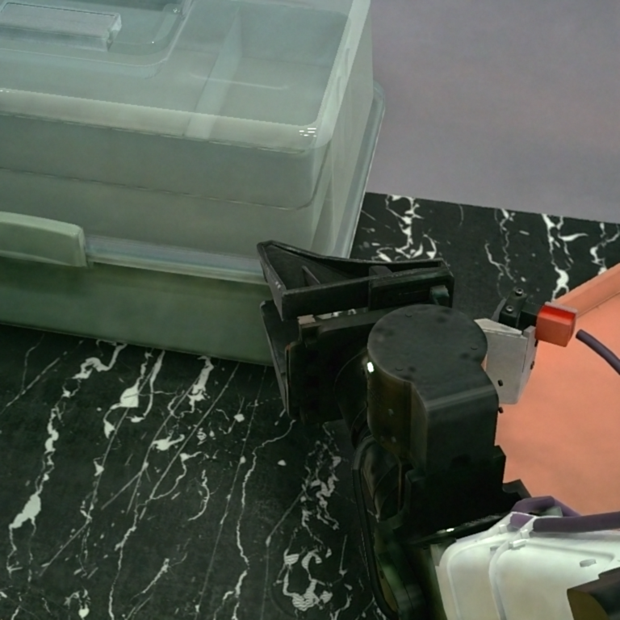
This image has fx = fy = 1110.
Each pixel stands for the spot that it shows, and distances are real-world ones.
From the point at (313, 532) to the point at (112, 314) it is 22cm.
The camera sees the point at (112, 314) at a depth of 80cm.
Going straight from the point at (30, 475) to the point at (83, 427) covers 5cm.
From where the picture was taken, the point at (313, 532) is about 72cm away.
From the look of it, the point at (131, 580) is 70cm from the camera.
